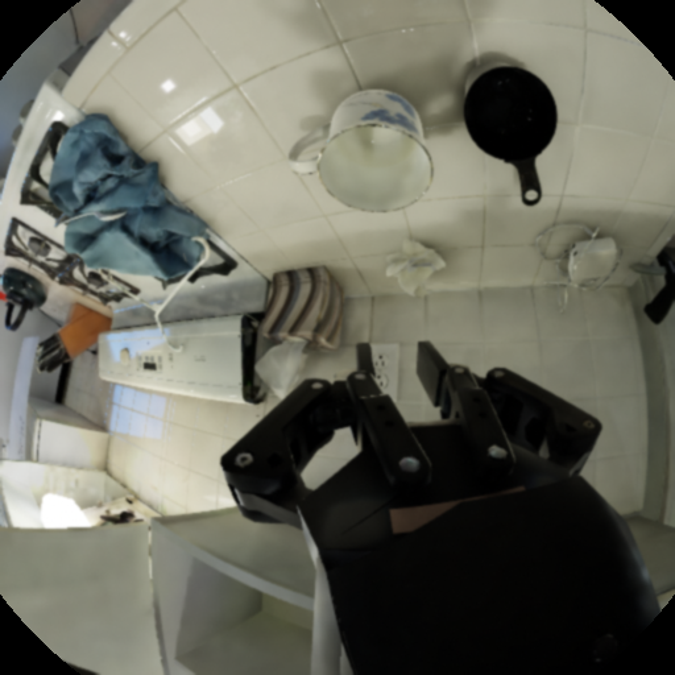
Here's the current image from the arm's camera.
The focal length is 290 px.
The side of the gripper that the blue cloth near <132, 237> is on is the left.
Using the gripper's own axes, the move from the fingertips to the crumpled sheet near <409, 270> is 3.4 inches to the right, 0.1 inches up and 12.8 inches forward.
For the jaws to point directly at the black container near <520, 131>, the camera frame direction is up.
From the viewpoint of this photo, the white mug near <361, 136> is 9.9 inches away.
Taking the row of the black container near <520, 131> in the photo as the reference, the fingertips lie below it.
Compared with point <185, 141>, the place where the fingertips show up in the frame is lower.
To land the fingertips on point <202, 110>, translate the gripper 7.0 inches to the left, 8.6 inches up and 5.7 inches forward.
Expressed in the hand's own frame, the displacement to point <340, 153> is 1.2 inches to the left, 5.8 inches up and 5.4 inches forward.
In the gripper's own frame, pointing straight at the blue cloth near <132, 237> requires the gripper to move up.
